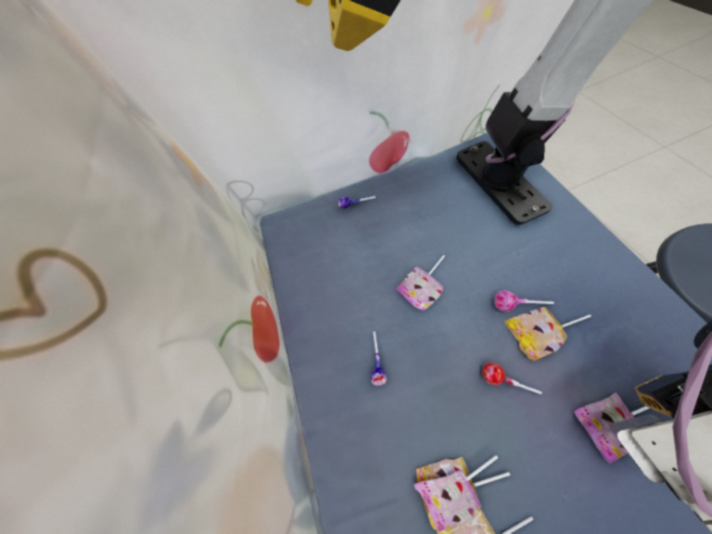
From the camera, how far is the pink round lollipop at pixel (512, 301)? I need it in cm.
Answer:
~34 centimeters.
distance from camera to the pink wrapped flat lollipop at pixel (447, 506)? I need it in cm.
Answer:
~27 centimeters.
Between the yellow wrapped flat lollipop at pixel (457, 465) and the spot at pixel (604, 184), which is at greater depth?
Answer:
The spot at pixel (604, 184).
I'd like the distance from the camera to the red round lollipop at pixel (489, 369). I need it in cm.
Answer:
~32 centimeters.
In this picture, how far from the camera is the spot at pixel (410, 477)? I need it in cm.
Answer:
~30 centimeters.
